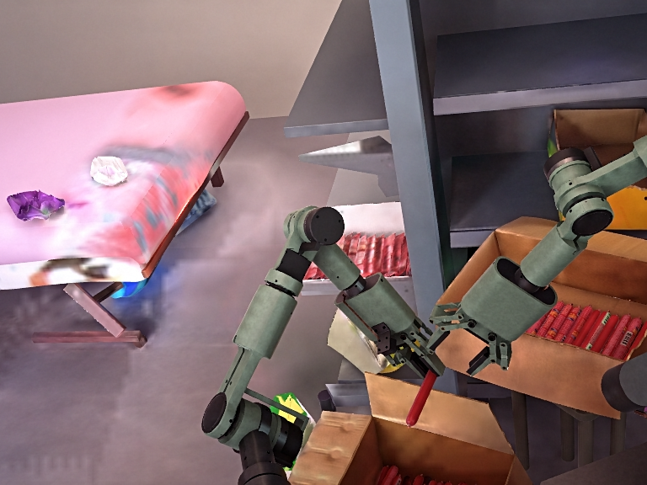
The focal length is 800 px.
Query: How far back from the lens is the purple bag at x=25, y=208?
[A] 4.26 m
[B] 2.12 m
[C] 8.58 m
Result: [B] 2.12 m
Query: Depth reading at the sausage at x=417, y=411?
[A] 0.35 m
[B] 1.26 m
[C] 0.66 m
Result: [B] 1.26 m
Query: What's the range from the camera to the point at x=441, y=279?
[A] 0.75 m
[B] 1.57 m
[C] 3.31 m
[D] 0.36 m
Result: [B] 1.57 m
